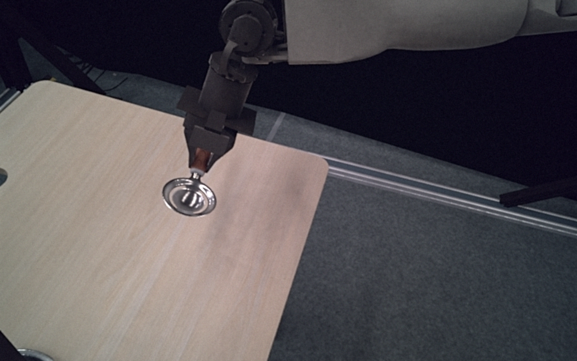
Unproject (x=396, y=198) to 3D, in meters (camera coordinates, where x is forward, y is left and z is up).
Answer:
(1.649, -0.376, -0.064)

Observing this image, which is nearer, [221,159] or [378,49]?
[378,49]

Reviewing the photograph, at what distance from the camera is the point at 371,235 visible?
1.536 m

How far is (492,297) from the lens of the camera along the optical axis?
1430 mm

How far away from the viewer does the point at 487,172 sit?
1723mm

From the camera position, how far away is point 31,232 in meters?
0.705

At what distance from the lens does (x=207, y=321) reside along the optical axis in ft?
2.107

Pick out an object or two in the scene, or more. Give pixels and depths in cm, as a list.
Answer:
- utensil [185,197]: 64.8 cm

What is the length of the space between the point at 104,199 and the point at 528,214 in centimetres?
140.6

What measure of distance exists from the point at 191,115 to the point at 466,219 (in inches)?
50.09

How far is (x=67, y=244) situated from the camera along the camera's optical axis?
0.697 m

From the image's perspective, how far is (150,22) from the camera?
1.685 meters

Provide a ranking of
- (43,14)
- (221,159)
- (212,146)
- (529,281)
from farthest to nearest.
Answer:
(43,14), (529,281), (221,159), (212,146)

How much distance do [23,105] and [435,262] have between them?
1.204 meters

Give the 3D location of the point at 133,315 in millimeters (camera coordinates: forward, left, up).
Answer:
(638, 209, -181)

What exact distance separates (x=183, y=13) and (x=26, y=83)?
69.2 cm

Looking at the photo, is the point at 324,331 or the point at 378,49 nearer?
the point at 378,49

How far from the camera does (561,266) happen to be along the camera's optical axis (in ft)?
5.020
